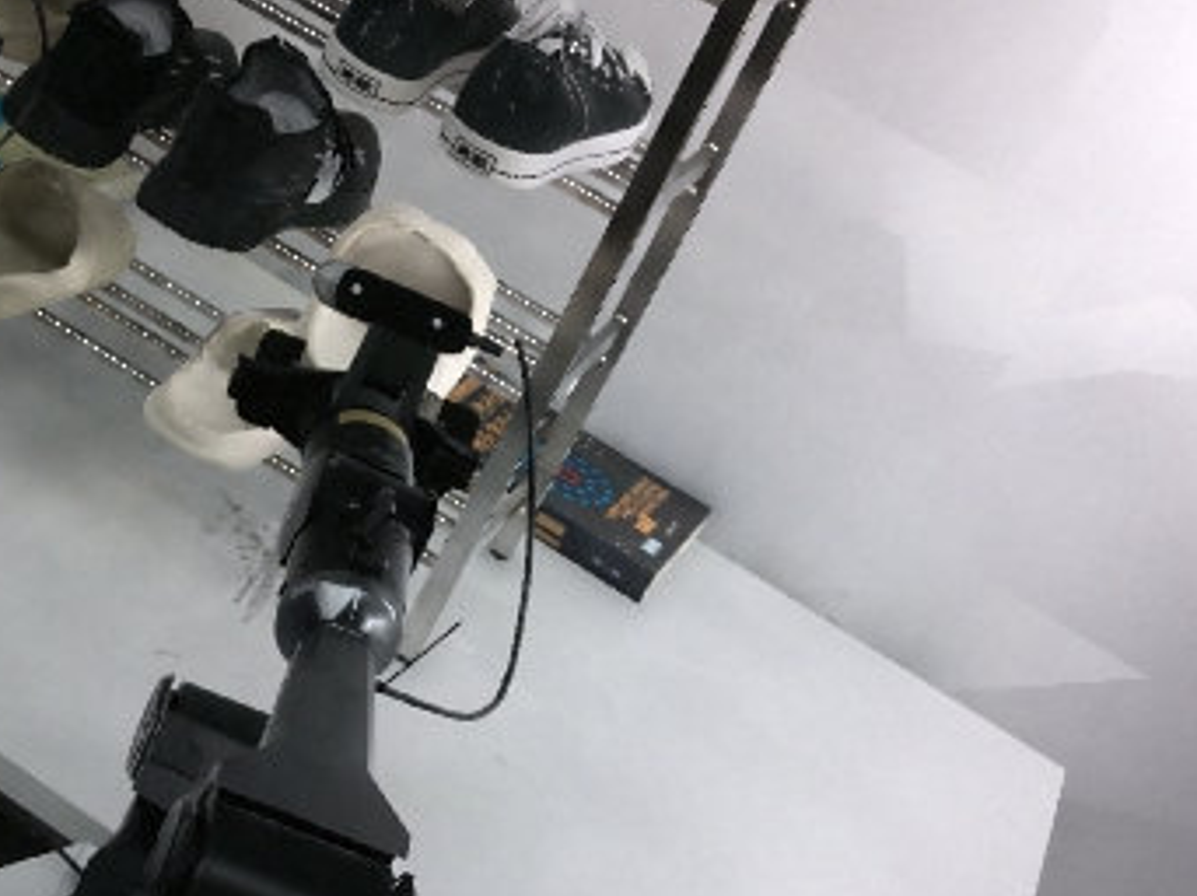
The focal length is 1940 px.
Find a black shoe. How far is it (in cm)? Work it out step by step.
Location: (267, 141)
Opposite edges: (187, 241), (332, 96)
Size in pixels = √((332 − 187)² + (241 − 96)²) = 205 px
Actual size ≈ 14.5 cm
Distance = focal length × actual size ÷ size in pixels = 1940 × 14.5 ÷ 205 = 137.2 cm
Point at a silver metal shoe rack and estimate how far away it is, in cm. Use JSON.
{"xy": [593, 369], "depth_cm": 149.1}
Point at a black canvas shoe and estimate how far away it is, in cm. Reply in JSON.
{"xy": [537, 89], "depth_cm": 115.3}
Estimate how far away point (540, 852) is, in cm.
129.7
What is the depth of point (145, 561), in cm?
138.1
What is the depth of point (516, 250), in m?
1.75
